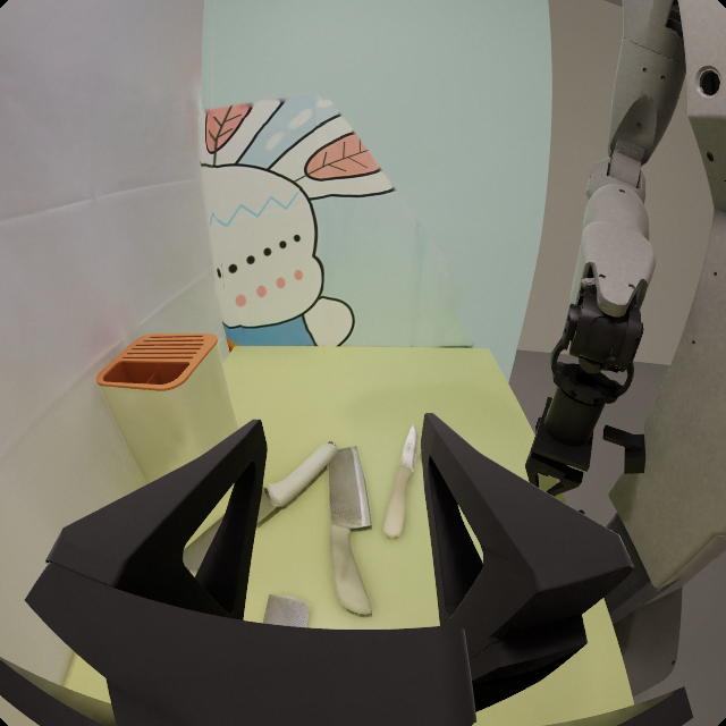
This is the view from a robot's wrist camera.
Can you see whether the white handled chef knife at pixel <286, 488> or the surface at <284, 614> is farther from the camera?
The white handled chef knife at pixel <286, 488>
farther from camera: the surface at <571, 665> or the small paring knife at pixel <405, 471>?
The small paring knife at pixel <405, 471>
What's the depth to the cleaver at pixel <348, 495>? Roughly is fine. Write numbers in words.
Forty-five centimetres
What's the distance from my viewpoint to the surface at <699, 465>? Roughly is fine. Write numbers in words.
Twenty-three centimetres
